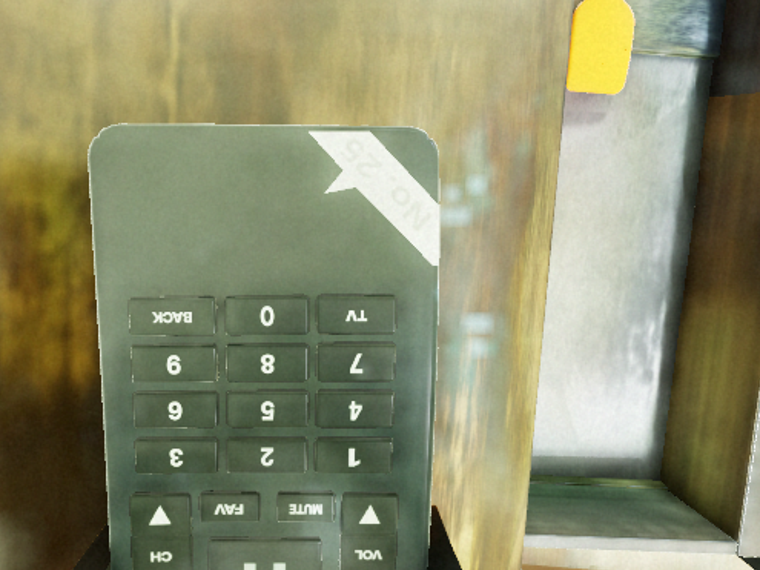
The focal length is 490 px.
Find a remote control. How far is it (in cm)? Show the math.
Position in the image: (260, 261)
Edge pixels: (101, 372), (437, 372)
Size in the image = 437 - 101 = 336 px
Actual size ~ 5.2 cm
Distance from the camera = focal length * actual size / size in the image = 490 * 5.2 / 336 = 7.6 cm
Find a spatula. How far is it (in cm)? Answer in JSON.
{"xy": [610, 59], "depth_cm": 42.2}
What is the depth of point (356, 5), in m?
0.161
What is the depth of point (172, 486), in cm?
7.8
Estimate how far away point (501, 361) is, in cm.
27.6
